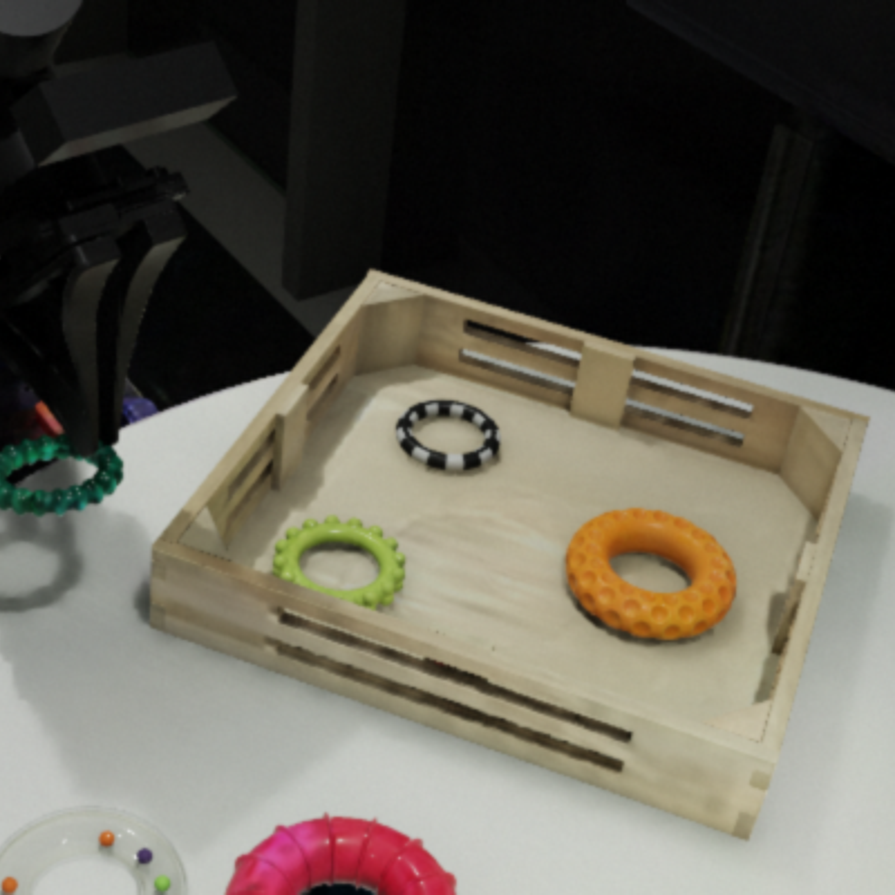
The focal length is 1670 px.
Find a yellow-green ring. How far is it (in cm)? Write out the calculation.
Location: (370, 544)
Edges: (286, 537), (404, 577)
Size in pixels = sqrt((404 - 286)^2 + (577 - 537)^2) = 125 px
True size: about 6.6 cm
Depth = focal length * true size / size in pixels = 1670 * 6.6 / 125 = 88.2 cm
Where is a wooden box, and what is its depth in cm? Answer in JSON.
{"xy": [426, 656], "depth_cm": 76.0}
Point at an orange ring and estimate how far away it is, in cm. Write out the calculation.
Location: (699, 553)
Edges: (566, 573), (736, 573)
Size in pixels = 736 - 566 = 170 px
True size: about 8.8 cm
Depth = focal length * true size / size in pixels = 1670 * 8.8 / 170 = 86.4 cm
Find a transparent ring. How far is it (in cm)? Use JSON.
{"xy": [126, 842], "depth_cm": 69.1}
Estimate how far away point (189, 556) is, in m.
0.79
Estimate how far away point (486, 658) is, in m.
0.75
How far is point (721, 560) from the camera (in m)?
0.86
